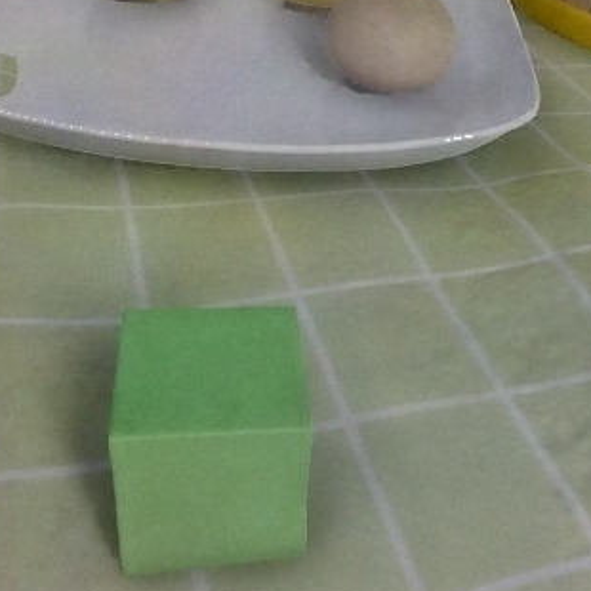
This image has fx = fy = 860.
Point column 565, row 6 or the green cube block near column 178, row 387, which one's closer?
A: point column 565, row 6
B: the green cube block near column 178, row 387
B
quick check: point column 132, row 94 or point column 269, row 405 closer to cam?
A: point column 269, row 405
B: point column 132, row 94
A
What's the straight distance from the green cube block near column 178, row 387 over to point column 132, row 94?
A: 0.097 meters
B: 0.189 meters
B
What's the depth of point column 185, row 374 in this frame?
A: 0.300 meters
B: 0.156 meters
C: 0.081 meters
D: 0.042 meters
B
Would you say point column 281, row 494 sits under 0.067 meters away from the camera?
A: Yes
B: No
B
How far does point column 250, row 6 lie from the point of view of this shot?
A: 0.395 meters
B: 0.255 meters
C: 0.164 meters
A
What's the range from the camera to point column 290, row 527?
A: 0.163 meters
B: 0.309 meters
A
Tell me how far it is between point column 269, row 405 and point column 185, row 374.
0.017 meters
